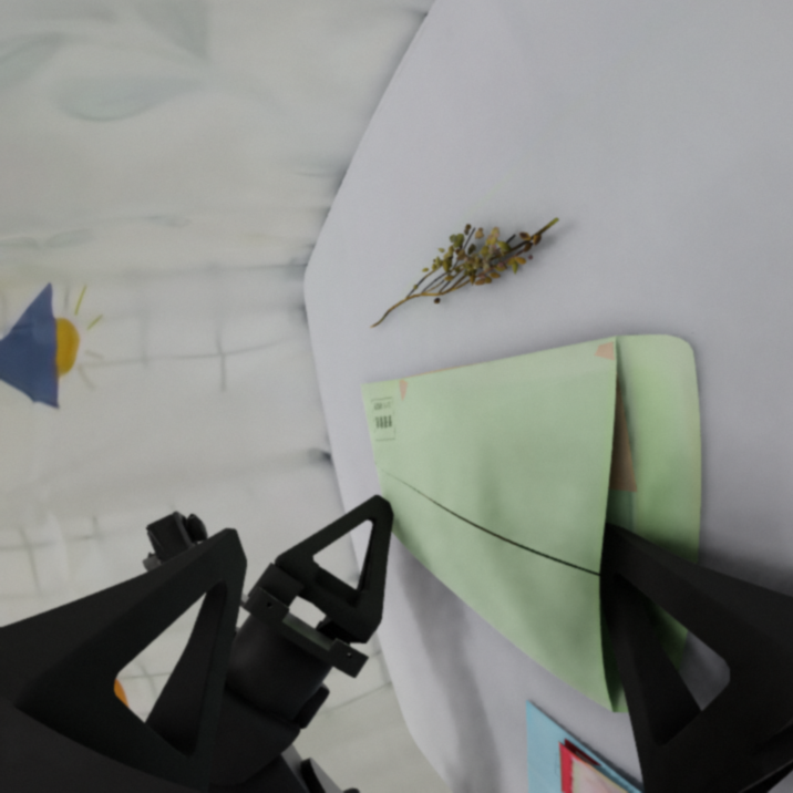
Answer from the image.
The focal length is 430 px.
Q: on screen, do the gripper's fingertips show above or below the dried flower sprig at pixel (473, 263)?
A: below
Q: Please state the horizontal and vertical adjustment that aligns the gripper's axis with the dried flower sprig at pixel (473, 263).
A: right 19 millimeters, up 67 millimeters
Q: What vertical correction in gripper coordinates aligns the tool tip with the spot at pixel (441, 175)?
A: up 99 millimeters
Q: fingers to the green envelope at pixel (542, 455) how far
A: roughly 42 millimeters
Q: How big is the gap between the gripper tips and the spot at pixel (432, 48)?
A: roughly 191 millimeters
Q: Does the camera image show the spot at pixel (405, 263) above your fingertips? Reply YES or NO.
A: YES
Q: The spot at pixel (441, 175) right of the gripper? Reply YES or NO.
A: YES
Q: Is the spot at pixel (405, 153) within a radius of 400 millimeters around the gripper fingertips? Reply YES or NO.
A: YES
